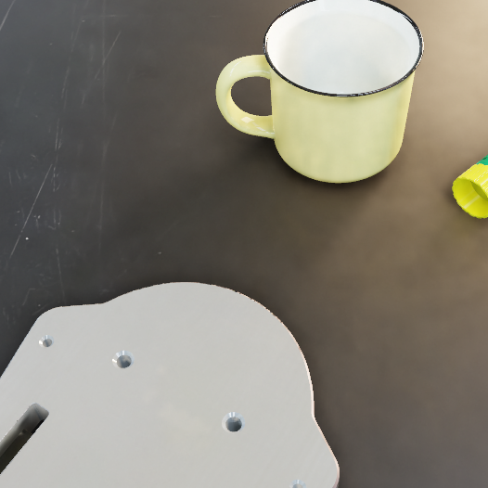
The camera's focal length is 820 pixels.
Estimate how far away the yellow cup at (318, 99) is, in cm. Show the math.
Actual size ≈ 11.6 cm
Endpoints: (280, 154), (387, 2)
Apparent size = √((387 − 280)² + (154 − 2)²) = 186 px
Distance from the camera = focal length × actual size / apparent size = 820 × 11.6 / 186 = 51.1 cm
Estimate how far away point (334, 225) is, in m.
0.516
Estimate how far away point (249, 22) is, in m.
0.651
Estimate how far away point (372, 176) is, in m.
0.539
